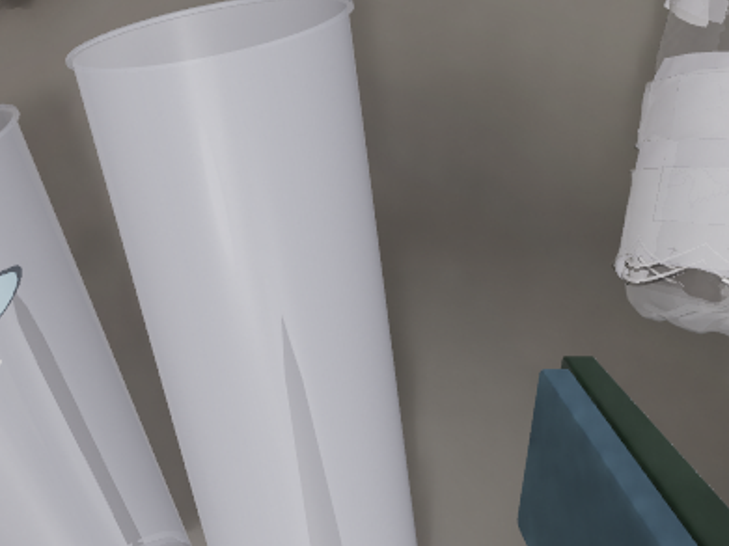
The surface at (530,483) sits 101 mm from the camera.
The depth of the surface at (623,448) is 84 mm.
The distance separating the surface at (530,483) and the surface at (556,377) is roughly 15 mm.
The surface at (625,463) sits 82 mm from the camera.
